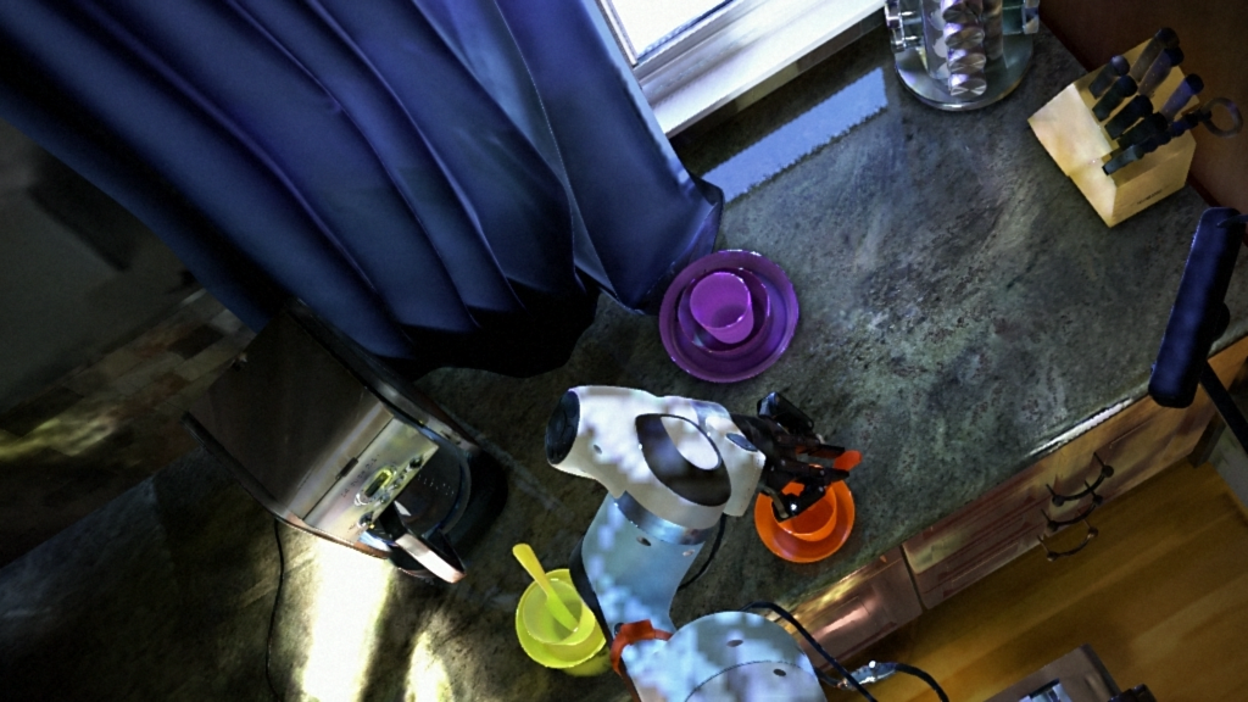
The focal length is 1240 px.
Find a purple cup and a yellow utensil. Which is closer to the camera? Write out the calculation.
Purple cup: pixel (718, 316), depth ≈ 164.3 cm
Yellow utensil: pixel (524, 551), depth ≈ 145.8 cm
Depths: 145.8 < 164.3
Closer to the camera: yellow utensil
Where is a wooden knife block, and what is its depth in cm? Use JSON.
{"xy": [1141, 109], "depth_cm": 126.5}
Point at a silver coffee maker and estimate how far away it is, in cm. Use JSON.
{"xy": [283, 404], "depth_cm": 136.9}
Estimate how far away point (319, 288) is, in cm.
154.6
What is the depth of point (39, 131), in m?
1.147
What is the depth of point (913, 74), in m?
1.672
